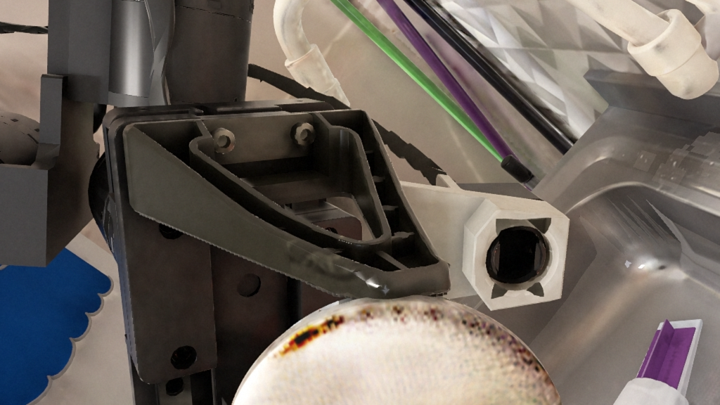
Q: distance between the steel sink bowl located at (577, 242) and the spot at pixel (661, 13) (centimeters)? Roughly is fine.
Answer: 43
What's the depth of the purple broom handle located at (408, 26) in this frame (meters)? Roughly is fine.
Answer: 0.96
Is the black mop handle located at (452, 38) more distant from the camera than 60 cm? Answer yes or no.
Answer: yes
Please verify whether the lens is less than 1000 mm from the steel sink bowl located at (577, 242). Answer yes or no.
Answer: yes
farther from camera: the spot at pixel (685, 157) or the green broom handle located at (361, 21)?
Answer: green broom handle located at (361, 21)
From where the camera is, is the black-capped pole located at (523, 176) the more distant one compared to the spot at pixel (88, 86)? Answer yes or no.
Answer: yes
